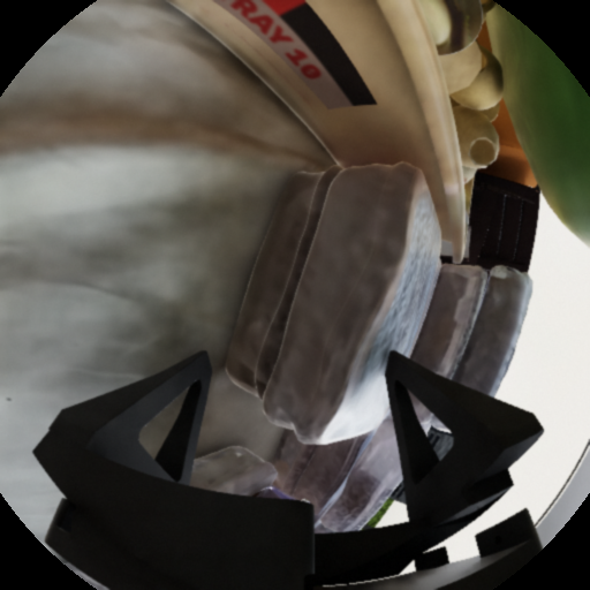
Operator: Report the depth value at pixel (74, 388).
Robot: 69 mm
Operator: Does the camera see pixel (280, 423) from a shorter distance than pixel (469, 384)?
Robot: yes
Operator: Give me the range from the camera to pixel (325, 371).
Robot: 90 mm
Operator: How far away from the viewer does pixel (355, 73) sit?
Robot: 68 mm
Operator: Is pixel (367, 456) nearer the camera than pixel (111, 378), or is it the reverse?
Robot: pixel (111, 378)
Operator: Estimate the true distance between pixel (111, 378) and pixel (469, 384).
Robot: 220 mm
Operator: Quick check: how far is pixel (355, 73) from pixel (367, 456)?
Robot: 249 mm
